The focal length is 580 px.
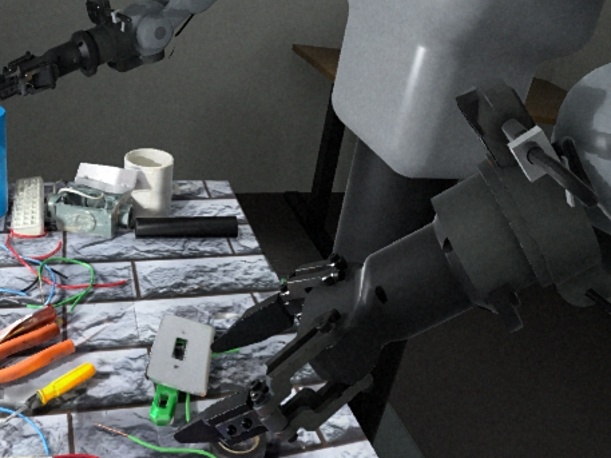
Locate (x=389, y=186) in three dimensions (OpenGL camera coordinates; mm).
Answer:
(93, 47, -634)

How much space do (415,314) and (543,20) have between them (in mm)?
330

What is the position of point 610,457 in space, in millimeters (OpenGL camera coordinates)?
(939, -724, -1540)

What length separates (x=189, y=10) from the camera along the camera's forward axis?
35.87 inches

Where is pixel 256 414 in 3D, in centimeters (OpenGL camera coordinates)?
(-2.5, -9.0, -27.2)

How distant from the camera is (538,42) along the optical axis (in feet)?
1.584

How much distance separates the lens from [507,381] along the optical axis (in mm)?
1825

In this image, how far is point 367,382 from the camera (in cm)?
27.5

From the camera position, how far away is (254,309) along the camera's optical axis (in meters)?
0.373

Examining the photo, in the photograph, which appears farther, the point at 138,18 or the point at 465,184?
the point at 138,18

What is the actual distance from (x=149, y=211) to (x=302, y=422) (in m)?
0.688

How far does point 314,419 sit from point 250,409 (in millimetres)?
31

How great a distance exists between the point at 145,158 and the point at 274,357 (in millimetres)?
722

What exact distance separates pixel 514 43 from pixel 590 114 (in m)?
0.283

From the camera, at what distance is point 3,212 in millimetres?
840

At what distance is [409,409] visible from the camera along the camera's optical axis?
1.659 metres

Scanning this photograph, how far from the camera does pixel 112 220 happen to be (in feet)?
2.752

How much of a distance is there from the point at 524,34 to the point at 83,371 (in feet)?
1.819

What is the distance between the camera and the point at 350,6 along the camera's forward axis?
631mm
